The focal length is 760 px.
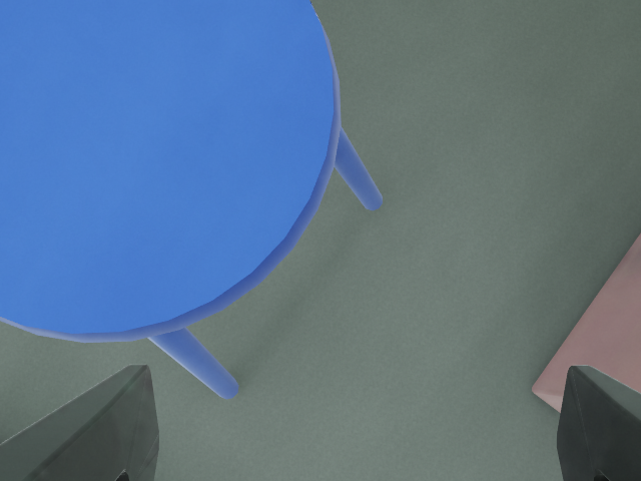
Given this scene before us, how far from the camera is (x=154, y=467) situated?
0.11m

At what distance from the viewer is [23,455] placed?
0.07m

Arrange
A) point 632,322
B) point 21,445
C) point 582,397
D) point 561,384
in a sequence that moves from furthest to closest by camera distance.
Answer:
point 561,384 → point 632,322 → point 582,397 → point 21,445

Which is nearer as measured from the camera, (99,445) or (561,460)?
(99,445)

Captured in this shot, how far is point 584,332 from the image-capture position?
2.735ft

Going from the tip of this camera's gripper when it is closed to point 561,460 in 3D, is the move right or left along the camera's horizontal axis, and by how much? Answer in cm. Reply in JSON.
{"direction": "right", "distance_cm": 2.8}

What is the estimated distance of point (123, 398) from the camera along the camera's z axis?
0.298ft

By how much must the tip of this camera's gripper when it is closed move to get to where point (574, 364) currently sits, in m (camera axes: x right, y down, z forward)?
(0.258, 0.106, 0.679)

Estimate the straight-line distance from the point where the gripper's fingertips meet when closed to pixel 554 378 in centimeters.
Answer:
76.4

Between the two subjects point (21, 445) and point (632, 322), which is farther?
point (632, 322)

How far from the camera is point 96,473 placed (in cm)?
8.2

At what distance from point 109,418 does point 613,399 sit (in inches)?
2.24

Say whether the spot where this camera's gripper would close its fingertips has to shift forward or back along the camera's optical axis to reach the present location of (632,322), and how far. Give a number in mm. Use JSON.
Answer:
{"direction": "forward", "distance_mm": 600}

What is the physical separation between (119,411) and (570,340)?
84.0cm

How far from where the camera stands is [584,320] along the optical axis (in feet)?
2.85

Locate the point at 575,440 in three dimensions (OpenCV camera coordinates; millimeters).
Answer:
(33, 26, 99)

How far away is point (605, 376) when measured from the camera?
95 millimetres

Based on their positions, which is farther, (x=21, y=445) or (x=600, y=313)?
(x=600, y=313)

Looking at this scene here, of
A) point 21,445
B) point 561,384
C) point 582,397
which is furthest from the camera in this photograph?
point 561,384

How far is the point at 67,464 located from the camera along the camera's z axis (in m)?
0.07

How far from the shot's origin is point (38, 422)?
0.262 ft

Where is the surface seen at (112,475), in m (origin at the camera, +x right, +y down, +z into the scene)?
(-0.024, 0.027, 0.087)

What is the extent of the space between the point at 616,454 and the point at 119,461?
57 mm

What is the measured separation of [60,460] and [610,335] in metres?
0.74

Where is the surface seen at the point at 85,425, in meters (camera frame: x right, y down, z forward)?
(-0.024, 0.019, 0.079)

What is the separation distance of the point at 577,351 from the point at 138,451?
77.5 cm
